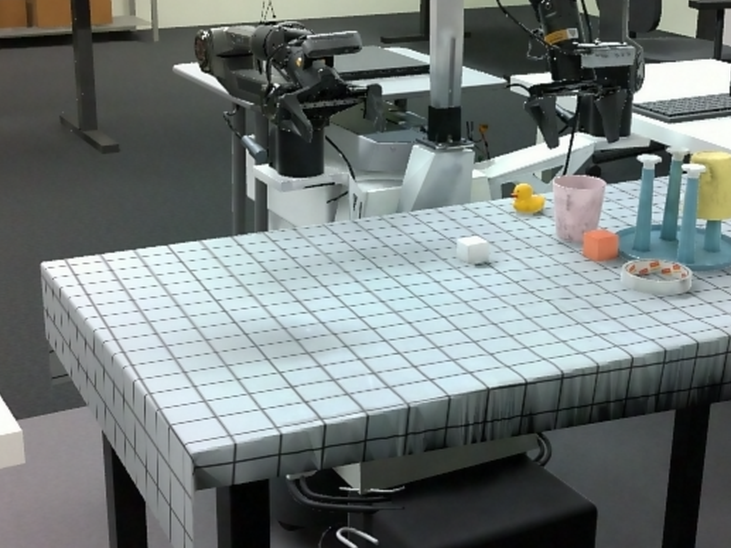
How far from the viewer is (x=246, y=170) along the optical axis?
2.54 m

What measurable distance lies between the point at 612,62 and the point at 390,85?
647mm

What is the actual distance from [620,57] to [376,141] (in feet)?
1.78

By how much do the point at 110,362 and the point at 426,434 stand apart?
0.37m

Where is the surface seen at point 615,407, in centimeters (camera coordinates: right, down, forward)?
(28.3, 15.1, 144.3)

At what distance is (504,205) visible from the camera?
6.533 feet

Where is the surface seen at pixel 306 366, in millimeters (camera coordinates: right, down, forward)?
(-65, 101, 1402)

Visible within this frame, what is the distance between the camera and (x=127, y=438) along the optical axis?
1422 millimetres

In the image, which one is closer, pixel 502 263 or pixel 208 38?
pixel 502 263

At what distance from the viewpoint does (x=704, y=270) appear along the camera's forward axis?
1.70 metres

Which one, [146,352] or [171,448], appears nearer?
[171,448]

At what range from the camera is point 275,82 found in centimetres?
188.7

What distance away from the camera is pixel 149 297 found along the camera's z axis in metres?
1.60

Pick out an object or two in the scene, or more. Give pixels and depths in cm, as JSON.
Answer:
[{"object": "pink cup", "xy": [574, 215], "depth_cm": 179.6}, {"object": "blue cup stand", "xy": [632, 242], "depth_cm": 181.6}, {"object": "orange block", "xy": [603, 243], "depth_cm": 173.1}, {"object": "yellow duck", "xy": [522, 191], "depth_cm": 194.1}, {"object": "white block", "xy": [477, 245], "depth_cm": 172.3}, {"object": "white tape roll", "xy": [636, 281], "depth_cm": 163.1}]

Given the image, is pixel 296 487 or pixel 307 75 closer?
pixel 307 75

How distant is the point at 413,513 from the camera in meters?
2.18

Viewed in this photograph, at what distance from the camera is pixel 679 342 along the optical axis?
1.47 meters

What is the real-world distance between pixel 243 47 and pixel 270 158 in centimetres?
20.0
